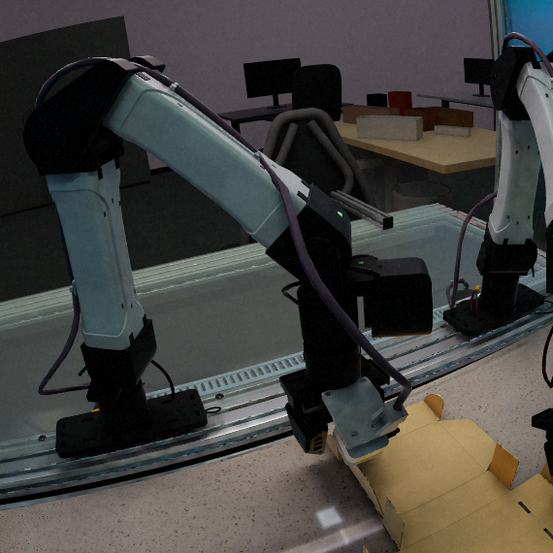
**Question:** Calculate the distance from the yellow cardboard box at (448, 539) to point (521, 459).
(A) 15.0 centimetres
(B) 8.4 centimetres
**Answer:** A

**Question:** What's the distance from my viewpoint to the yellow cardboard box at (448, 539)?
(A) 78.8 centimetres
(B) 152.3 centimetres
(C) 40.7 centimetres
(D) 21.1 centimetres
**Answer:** C

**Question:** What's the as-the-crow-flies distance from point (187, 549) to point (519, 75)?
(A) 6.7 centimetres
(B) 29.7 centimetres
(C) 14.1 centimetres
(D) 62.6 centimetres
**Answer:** D

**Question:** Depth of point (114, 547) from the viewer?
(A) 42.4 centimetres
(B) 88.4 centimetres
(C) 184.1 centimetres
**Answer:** A

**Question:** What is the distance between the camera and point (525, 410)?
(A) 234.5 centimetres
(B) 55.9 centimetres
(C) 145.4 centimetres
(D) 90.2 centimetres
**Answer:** B

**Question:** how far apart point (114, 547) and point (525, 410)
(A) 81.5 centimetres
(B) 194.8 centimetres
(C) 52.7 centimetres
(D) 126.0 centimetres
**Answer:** C

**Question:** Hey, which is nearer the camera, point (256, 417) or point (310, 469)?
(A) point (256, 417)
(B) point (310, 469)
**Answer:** B

